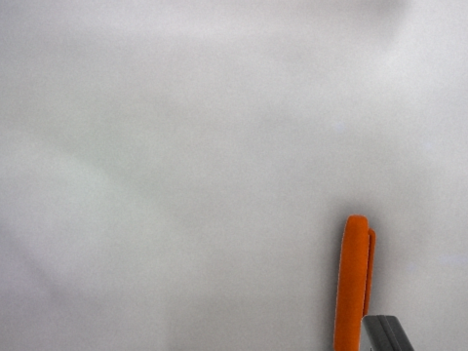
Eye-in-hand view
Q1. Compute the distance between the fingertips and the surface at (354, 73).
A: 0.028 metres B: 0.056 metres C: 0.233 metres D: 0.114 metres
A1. D

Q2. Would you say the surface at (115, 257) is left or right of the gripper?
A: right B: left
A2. B

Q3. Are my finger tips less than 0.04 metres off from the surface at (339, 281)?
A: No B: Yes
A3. A

